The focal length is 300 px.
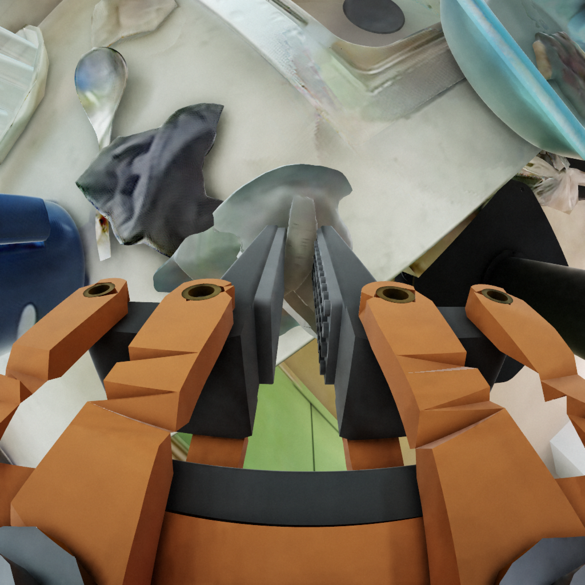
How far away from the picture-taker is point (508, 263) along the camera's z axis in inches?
22.17

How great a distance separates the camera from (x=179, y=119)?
0.659 feet

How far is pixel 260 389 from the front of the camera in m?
0.781

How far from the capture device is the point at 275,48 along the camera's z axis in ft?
0.677

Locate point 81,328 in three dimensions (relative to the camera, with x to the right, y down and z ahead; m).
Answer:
(-0.028, 0.005, 0.033)

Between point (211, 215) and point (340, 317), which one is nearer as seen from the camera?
point (340, 317)

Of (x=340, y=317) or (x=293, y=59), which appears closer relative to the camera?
(x=340, y=317)

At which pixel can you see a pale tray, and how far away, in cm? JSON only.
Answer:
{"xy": [8, 134], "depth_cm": 19.7}

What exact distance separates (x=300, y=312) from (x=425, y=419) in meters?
0.114

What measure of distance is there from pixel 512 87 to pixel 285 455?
754 millimetres

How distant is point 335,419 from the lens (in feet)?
3.736

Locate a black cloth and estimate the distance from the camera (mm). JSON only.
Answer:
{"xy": [169, 166], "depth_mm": 196}

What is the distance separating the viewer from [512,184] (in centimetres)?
57.1

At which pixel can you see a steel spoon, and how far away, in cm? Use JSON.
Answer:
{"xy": [93, 84], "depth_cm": 19.4}

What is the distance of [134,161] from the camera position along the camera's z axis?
0.633ft

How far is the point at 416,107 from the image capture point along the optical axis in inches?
8.48

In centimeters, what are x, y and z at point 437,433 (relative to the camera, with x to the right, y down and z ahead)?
(1.2, 1.2, 2.1)

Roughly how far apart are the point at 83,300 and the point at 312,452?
0.851 meters

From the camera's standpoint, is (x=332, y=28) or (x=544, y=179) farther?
(x=544, y=179)

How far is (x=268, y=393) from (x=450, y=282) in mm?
559
